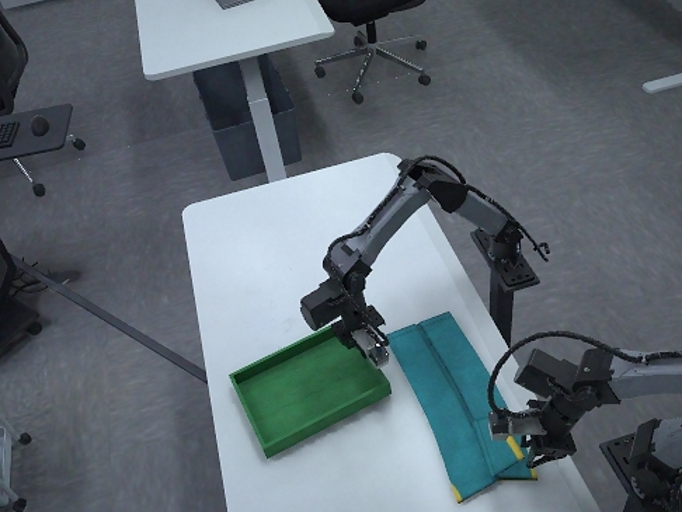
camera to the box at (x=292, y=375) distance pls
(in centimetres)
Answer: 151 centimetres
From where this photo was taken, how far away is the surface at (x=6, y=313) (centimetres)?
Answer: 279 centimetres
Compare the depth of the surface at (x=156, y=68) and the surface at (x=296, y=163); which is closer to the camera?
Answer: the surface at (x=156, y=68)
